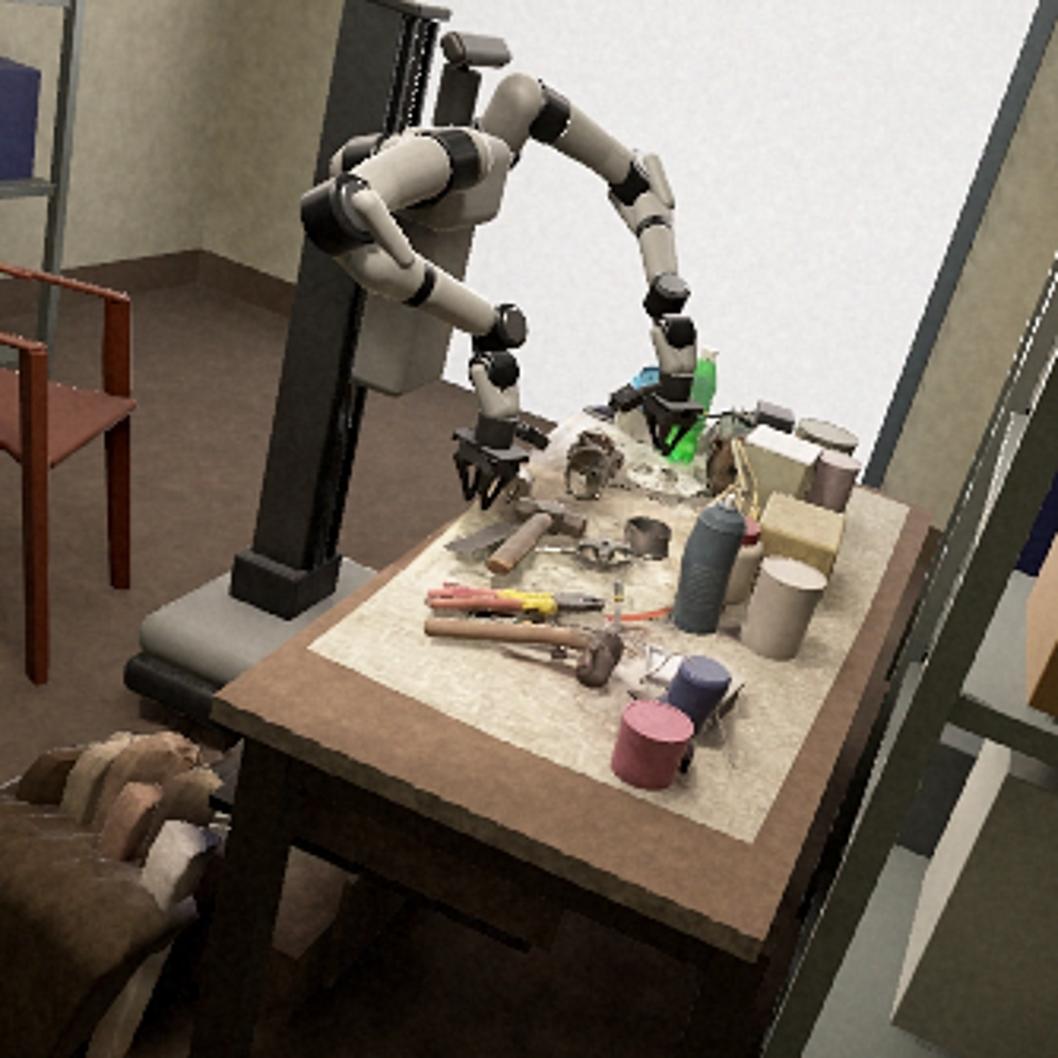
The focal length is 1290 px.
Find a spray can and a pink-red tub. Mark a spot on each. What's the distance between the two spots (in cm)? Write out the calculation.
Spray can: at (695, 581), depth ~ 178.7 cm
Pink-red tub: at (650, 723), depth ~ 144.1 cm
Offset across the image ~ 16.5 cm
Depth offset = 178.7 - 144.1 = 34.6 cm
Straight-line distance = sqrt(offset across the image**2 + depth offset**2) = sqrt(16.5**2 + 34.6**2) = 38.3 cm
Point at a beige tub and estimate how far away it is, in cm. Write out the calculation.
Pixel: (777, 638)
Edges: (761, 655), (799, 560)
Size in the image = sqrt((799 - 761)**2 + (655 - 560)**2) = 102 px
Real size ~ 14.6 cm
Depth = focal length * real size / size in the image = 1290 * 14.6 / 102 = 184.6 cm
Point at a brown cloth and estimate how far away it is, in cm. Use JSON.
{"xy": [90, 907], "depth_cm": 148.3}
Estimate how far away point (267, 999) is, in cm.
170.3
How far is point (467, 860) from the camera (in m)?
1.385
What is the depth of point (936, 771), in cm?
148.9
